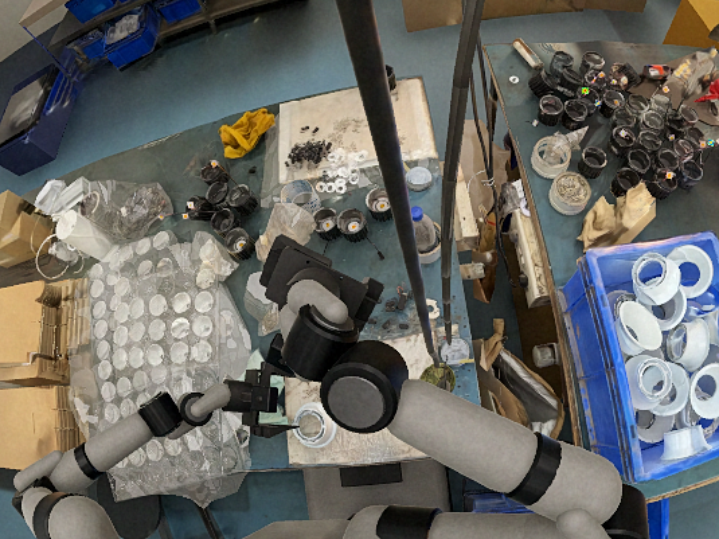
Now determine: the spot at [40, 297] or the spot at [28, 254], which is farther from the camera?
The spot at [28, 254]

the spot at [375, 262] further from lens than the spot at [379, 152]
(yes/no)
Yes

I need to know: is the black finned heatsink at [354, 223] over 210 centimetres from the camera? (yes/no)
No

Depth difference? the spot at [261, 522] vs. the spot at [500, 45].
~36.6 centimetres

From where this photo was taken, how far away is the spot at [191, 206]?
~95.9 centimetres

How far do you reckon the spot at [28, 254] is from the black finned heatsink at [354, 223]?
~111.5 centimetres

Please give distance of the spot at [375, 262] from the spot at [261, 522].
~119.3 centimetres

